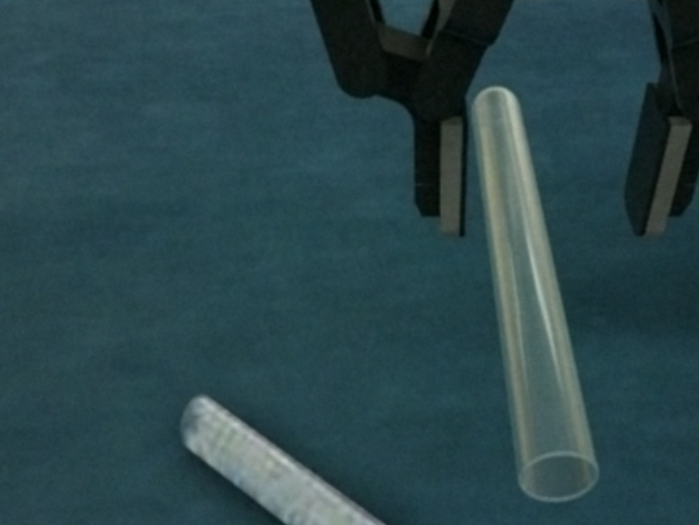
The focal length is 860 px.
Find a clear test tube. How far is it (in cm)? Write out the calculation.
Position in the image: (547, 357)
Edges: (495, 299), (560, 289)
Apparent size = sqrt((560 - 495)**2 + (299 - 289)**2) = 66 px
Actual size ~ 2.0 cm
Distance from the camera = focal length * actual size / apparent size = 860 * 2.0 / 66 = 26.1 cm
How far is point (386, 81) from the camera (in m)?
0.208
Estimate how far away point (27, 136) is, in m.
0.364
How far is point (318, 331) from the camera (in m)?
0.280
